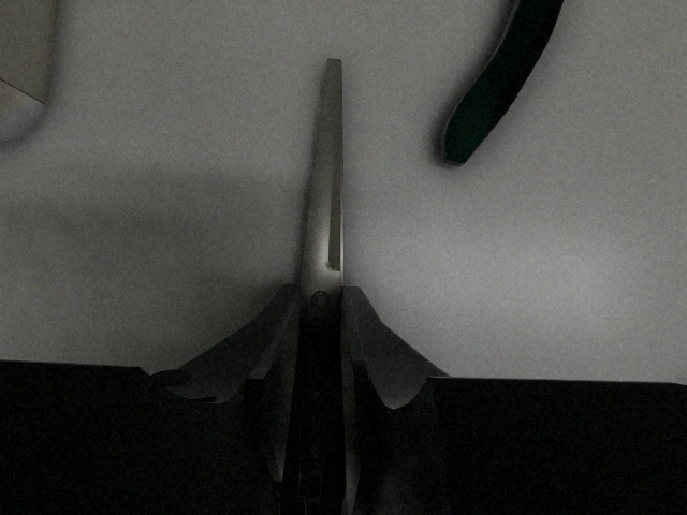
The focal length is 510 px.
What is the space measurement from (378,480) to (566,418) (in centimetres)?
4.8

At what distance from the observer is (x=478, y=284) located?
0.522 feet

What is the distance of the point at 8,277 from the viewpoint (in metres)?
0.155

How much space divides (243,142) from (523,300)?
101 millimetres

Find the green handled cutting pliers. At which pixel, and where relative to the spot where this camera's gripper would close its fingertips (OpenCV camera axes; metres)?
(536, 19), offset (0.062, -0.075, -0.001)

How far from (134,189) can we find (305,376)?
0.078 m

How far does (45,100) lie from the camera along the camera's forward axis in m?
0.153

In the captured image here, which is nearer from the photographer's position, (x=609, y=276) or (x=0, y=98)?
(x=0, y=98)

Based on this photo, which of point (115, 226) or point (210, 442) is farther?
point (115, 226)

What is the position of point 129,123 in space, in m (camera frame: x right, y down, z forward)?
(-0.066, -0.041, 0.156)

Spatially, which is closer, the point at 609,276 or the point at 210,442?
the point at 210,442

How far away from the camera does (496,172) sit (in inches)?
6.27

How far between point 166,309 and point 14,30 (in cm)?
8.6

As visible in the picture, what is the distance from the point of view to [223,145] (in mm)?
157

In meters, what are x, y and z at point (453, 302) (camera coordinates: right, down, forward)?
(0.035, 0.014, 0.159)

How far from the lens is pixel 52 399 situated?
1.38 inches

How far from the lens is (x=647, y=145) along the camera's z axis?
0.161 meters

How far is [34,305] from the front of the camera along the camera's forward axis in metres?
0.155
